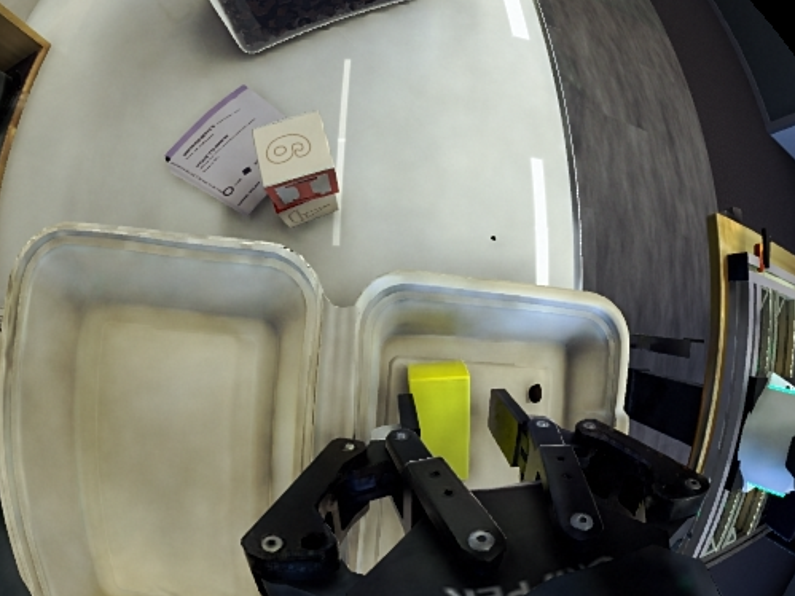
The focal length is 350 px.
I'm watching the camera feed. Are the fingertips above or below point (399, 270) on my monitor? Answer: The fingertips appear below point (399, 270) in the picture.
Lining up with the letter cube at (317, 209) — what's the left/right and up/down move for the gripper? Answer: Move the gripper 66mm left and 97mm up.
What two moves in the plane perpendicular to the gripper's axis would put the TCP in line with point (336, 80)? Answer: Shift 61mm left and 189mm up.
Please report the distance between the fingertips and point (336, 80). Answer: Point (336, 80) is 208mm away.
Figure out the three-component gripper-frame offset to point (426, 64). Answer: Estimate: 3mm left, 205mm up and 68mm forward.
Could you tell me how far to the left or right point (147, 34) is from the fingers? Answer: Roughly 224mm left.
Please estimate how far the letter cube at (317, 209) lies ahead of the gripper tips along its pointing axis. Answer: 31mm more.
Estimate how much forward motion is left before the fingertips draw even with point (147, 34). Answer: It's 75mm.
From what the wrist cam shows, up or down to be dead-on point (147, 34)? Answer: Go up to aim at point (147, 34).
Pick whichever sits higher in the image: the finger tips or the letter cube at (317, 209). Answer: In the image, the letter cube at (317, 209) appears higher than the finger tips.
